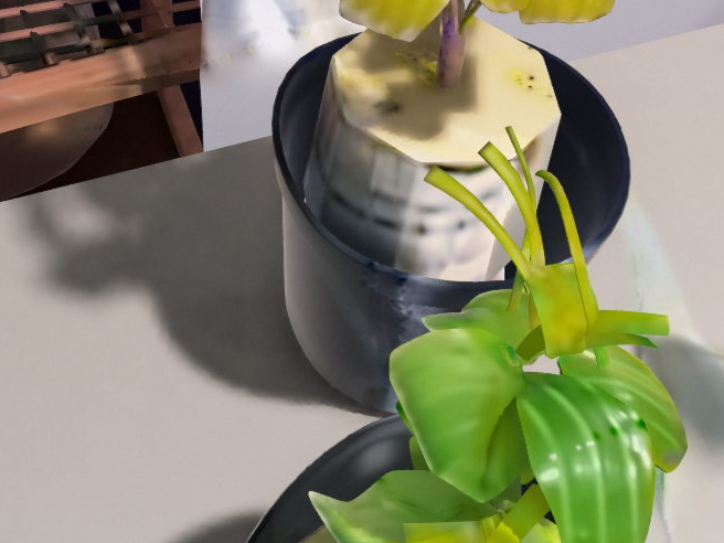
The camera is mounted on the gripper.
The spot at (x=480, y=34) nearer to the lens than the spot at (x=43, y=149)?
Yes
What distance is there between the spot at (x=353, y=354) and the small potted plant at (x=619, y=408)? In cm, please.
~17.6 centimetres
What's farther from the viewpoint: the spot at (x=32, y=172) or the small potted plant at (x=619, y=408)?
Farther: the spot at (x=32, y=172)
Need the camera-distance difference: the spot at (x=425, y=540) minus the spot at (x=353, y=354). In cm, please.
Depth difference is -17.5 centimetres.
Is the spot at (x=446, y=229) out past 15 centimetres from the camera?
Yes
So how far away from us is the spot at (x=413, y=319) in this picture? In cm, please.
The depth is 30.8 centimetres.
